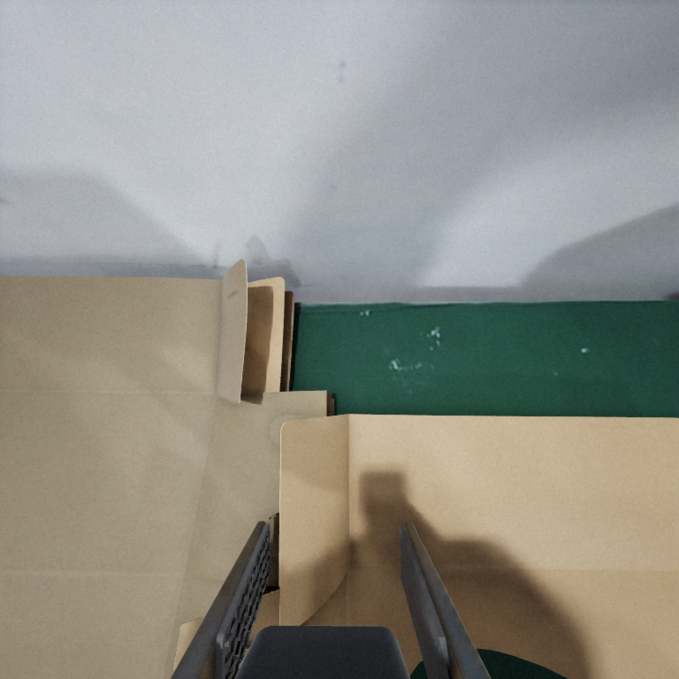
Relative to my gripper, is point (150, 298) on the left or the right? Left, I think.
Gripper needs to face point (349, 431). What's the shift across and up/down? Needs 0.009 metres to the right and 0.043 metres up to point at point (349, 431).
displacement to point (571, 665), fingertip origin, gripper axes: Point (571, 665) is 0.130 metres to the right, 0.075 metres down and 0.018 metres forward.
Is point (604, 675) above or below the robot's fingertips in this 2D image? In the 2D image, point (604, 675) is below the robot's fingertips.
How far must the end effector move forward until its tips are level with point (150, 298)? Estimated 0.064 metres.
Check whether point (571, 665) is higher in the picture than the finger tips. No.
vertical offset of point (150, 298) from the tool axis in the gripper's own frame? Offset is 0.138 metres up.
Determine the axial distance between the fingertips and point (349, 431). That'd be 0.042 metres.
